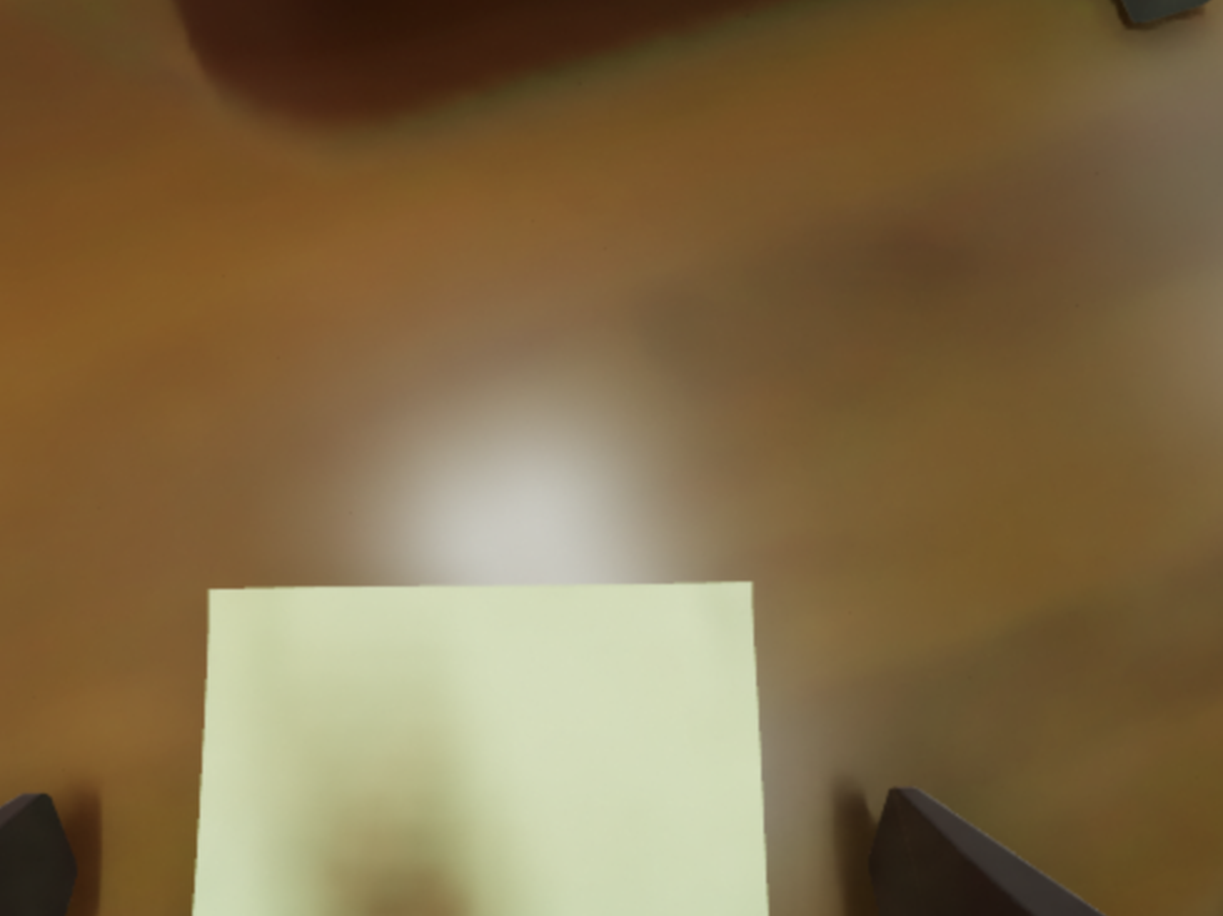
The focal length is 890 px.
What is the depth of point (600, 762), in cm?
12.1
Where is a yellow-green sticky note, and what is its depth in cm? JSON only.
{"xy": [535, 827], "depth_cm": 12.0}
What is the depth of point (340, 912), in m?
0.117
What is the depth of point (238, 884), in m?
0.117
